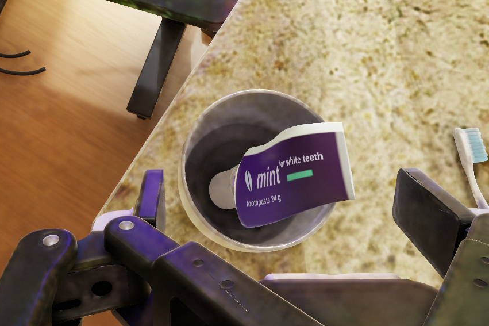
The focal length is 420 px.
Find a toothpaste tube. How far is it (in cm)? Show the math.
Location: (286, 189)
Opposite edges: (279, 133), (302, 212)
Size in the image = sqrt((302 - 279)^2 + (212 - 133)^2) = 82 px
Actual size ≈ 4.5 cm
Depth = focal length * actual size / size in the image = 420 * 4.5 / 82 = 23.0 cm
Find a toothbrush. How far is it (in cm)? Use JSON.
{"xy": [468, 144], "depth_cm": 30.7}
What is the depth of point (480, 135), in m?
0.319
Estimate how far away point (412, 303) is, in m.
0.086
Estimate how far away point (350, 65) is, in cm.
33.3
